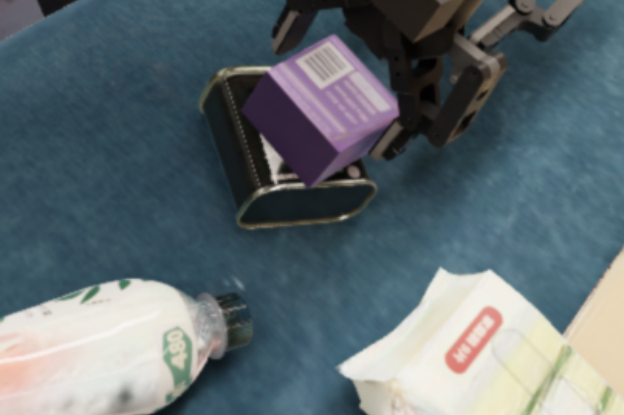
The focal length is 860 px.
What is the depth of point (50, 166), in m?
0.536
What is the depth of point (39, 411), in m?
0.392
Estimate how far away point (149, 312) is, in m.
0.422
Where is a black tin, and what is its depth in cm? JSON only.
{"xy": [245, 158], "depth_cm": 53.9}
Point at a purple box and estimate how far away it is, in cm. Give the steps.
Location: (327, 102)
Opposite edges: (274, 148), (367, 68)
Size in pixels = √((367 − 274)² + (148 − 68)²) = 123 px
Real size ≈ 7.9 cm
Distance = focal length × real size ÷ size in pixels = 860 × 7.9 ÷ 123 = 55.2 cm
